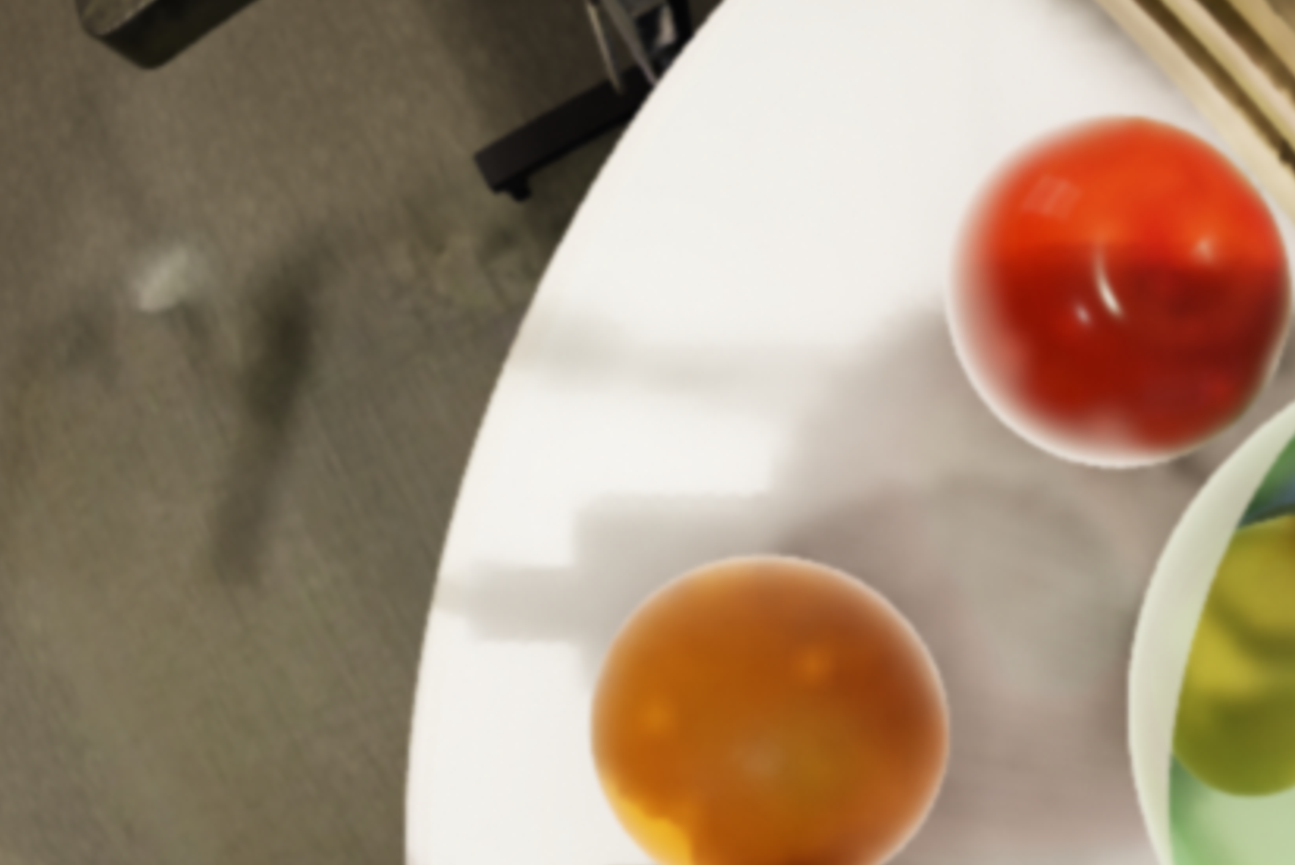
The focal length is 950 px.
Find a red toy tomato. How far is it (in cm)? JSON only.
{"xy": [1136, 287], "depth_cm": 15.6}
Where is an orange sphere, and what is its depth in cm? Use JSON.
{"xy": [762, 784], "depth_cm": 15.0}
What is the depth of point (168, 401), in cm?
128.7
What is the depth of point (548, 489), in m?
0.225
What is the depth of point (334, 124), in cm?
130.7
